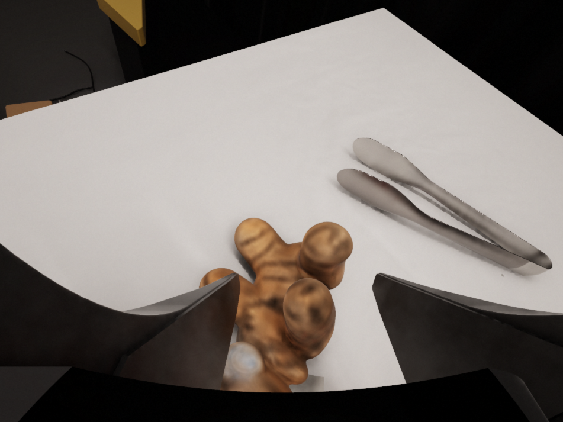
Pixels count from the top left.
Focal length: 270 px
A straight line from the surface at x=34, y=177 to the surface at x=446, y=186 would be four hundred seven millimetres long.
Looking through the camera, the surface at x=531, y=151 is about three hundred ninety-five millimetres away.
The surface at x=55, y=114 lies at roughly two hundred fifty-one millimetres from the camera.
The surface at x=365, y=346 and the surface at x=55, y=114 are three hundred forty-one millimetres apart.
